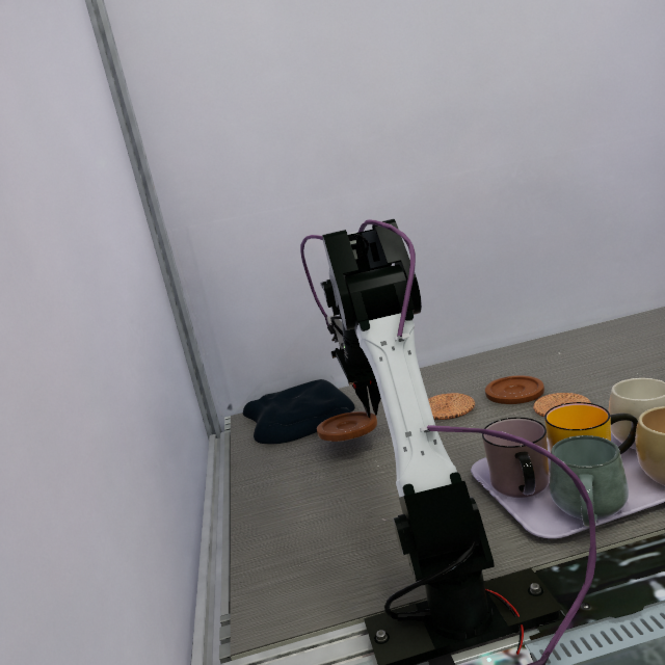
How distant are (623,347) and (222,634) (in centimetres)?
97.7

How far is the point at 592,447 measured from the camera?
2.679ft

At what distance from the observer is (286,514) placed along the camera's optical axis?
94.2 cm

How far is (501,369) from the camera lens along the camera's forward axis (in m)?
1.308

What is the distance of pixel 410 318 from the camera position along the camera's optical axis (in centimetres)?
69.0

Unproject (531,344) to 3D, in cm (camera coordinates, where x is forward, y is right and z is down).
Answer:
(140.9, 45.5, 2.7)

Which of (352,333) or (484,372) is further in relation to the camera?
(484,372)

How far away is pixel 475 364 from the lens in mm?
1364

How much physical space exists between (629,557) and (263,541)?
47.8 cm

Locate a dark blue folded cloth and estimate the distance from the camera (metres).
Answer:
(292, 420), 1.214 metres

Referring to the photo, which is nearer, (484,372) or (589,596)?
(589,596)

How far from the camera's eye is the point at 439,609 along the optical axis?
637 mm

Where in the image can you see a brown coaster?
[336, 431]

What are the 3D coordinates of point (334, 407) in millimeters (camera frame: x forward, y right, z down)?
(1231, 3, 151)

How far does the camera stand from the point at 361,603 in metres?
0.729

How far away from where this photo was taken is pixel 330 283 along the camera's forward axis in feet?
3.163

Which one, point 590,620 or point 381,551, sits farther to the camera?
point 381,551

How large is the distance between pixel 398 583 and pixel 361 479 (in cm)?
25.9
